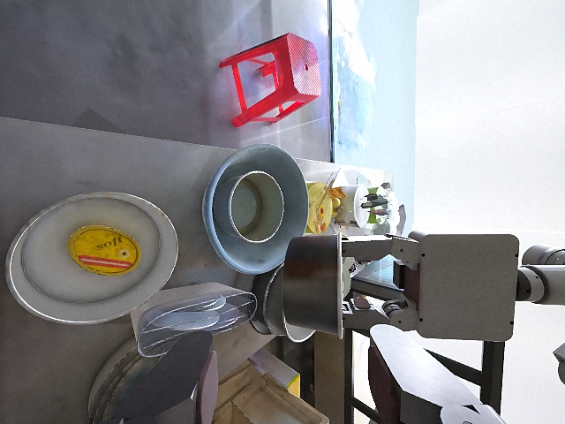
Question: How far back from the lens is the silver round cake pan at (37, 307)? No need to be exact. Spell it out.
Answer: Twenty-seven centimetres

Question: depth from camera for the red plastic stool at (303, 92)
No need to be exact. Spell it out.
Answer: One hundred nine centimetres

Question: Let me know the depth of the yellow oval tub at (104, 247). No need to be exact. Spell it out.
Answer: Thirty-three centimetres

Question: How distant is the silver round cake pan at (37, 307) from the point at (267, 400)? No need to be exact. Spell it out.
Answer: One hundred ten centimetres

Question: What's the length of the vector from the yellow oval tub at (104, 247) to the point at (71, 162)? No need to be exact. Spell it out.
Answer: Fourteen centimetres

Question: From the red plastic stool at (303, 92), how far is the point at (95, 236)? No need to be exact. Spell it out.
Answer: One hundred eight centimetres

